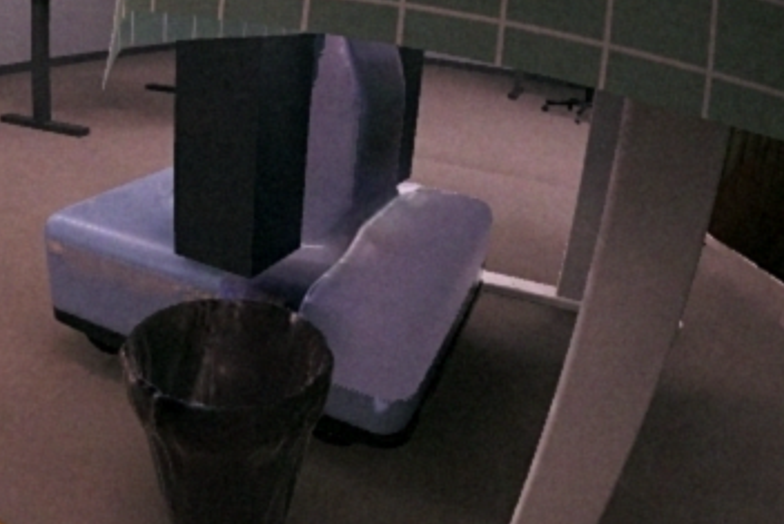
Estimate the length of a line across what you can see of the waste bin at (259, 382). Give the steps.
Physical span ≈ 20.4 cm
Edges: (140, 423), (315, 423)
Span in pixels = 315 − 140 = 175 px
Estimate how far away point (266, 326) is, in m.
0.853
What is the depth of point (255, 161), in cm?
81.8
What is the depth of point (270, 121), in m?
0.828
